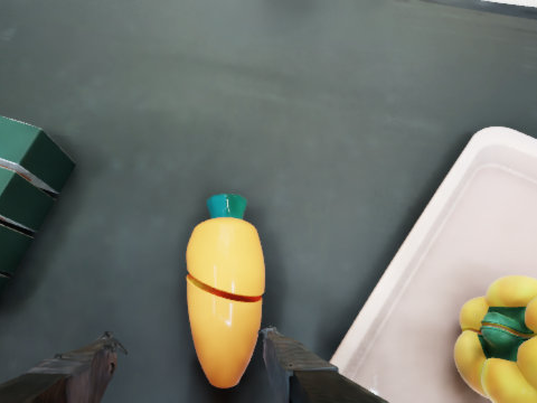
Q: How much more must the gripper move forward for its fingers to be level with the yellow pepper located at (519, 307), in centimetres?
A: 1.5 centimetres
Q: How much more must the gripper move forward for its fingers to be level with pixel (223, 345), in centimetres?
A: 1.2 centimetres
Q: Please give the horizontal and the vertical move that line up the jaws with the yellow pepper located at (519, 307).
A) right by 12.4 centimetres, up by 0.3 centimetres B) left by 12.4 centimetres, up by 0.3 centimetres
A: A)
Q: Relative to the gripper, how far over to the left or right is pixel (223, 345), in centimetres?
A: right by 0.9 centimetres
